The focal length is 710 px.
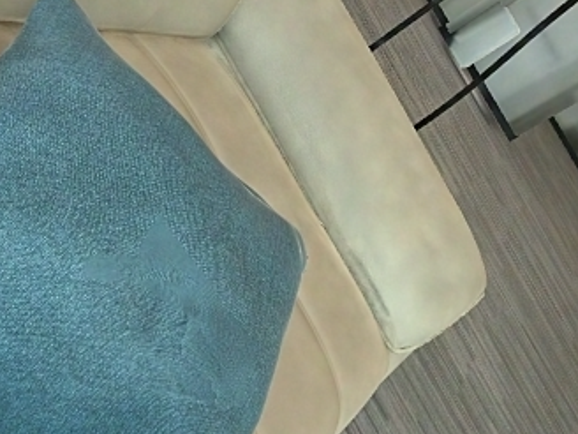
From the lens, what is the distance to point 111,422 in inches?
19.60

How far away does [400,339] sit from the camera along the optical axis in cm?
108.4

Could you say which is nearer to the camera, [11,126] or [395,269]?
[11,126]

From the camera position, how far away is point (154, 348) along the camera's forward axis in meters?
0.513

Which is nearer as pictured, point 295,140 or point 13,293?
point 13,293

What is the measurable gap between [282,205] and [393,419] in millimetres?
987

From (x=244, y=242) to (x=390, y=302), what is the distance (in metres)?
0.488

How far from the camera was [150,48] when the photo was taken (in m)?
0.972

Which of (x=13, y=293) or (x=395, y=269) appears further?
(x=395, y=269)

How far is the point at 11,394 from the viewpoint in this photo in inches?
18.40

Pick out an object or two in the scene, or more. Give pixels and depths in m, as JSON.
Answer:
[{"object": "blue cushion", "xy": [6, 209], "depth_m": 0.466}]

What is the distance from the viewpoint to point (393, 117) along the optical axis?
3.791 ft

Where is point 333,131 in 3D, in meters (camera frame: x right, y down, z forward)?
(0.070, -0.131, 1.084)

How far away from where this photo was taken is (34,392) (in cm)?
47.1

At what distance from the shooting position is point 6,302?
0.455m

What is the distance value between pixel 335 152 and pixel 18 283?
26.88 inches

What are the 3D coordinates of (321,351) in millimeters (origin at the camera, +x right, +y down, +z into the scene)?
(42, 172, 907)
